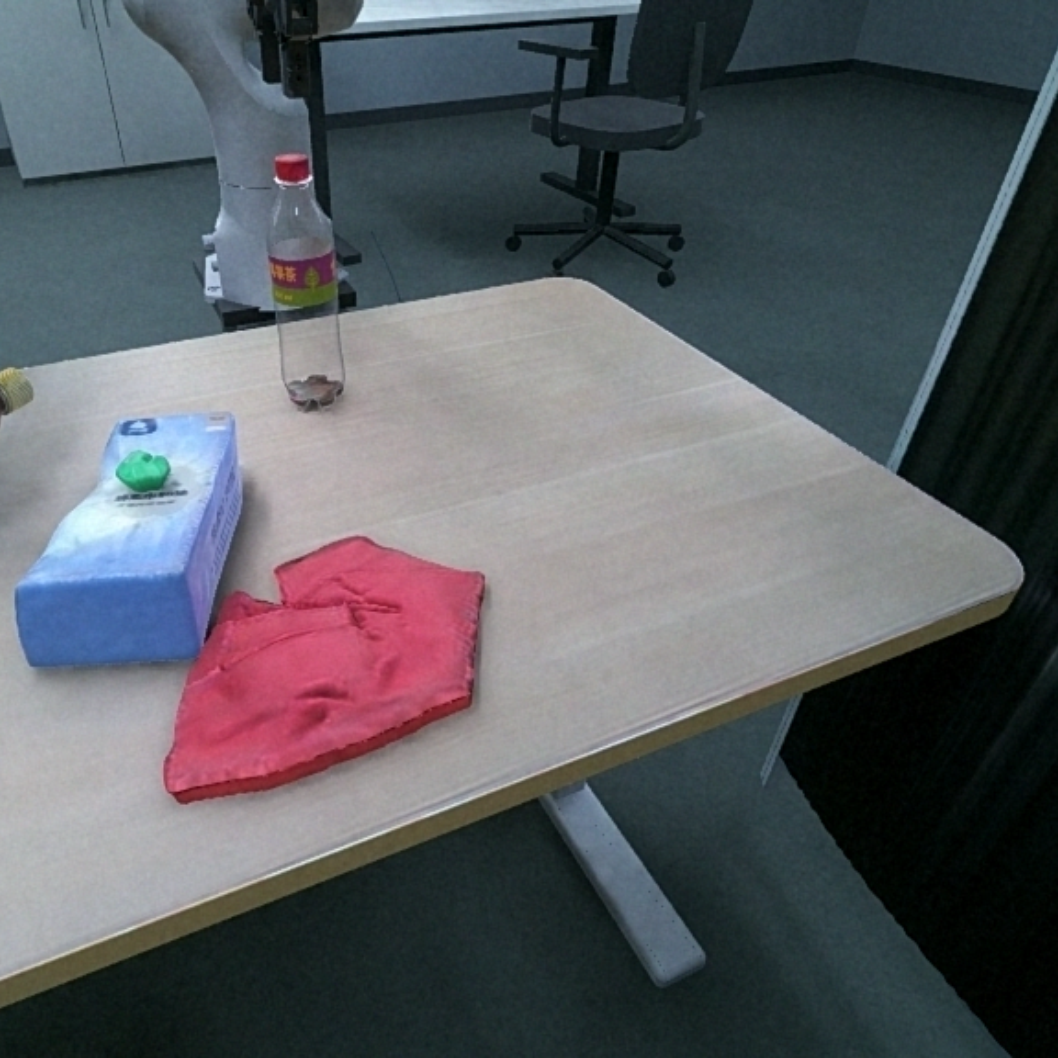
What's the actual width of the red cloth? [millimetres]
About 224 mm.
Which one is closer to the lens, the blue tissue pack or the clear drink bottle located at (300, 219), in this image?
The blue tissue pack.
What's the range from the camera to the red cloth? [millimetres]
About 516 mm.
